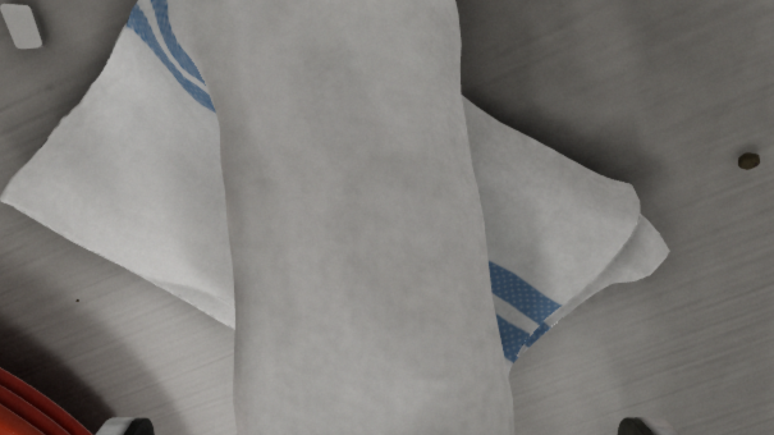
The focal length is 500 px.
how far left or right do the fingers have to go to be in line with the point at column 220, row 213
Measure in mm.
Should be 50 mm to the left.

Verify: TCP axis passes within 20 mm of the point at column 411, row 227.
No

Could you estimate how far the point at column 411, row 227 is from the camera (mm)?
104 mm.

How far is it, along the gripper's heading, from the fingertips to the red plate at pixel column 33, row 415 (mm)?
56 mm or so.

